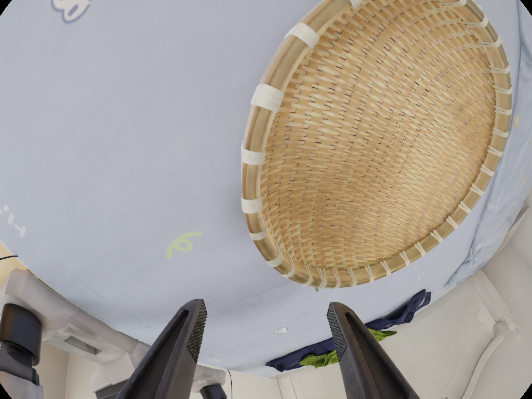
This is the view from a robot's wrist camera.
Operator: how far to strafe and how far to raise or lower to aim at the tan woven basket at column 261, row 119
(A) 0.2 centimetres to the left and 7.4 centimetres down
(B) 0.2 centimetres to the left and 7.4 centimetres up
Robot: (B)
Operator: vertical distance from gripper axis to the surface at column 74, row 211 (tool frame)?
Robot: 0.5 centimetres up
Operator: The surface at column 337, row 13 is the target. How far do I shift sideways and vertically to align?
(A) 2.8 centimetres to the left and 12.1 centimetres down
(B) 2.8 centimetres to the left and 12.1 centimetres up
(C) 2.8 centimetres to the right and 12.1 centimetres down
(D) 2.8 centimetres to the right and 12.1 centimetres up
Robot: (D)
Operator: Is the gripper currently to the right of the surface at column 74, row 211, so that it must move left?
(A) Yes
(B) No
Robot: (A)
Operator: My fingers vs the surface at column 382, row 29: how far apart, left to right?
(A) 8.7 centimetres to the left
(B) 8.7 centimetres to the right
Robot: (B)
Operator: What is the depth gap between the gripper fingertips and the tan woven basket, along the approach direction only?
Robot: 2.8 centimetres
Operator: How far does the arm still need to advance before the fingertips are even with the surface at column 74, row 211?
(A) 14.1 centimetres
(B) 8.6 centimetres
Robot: (B)
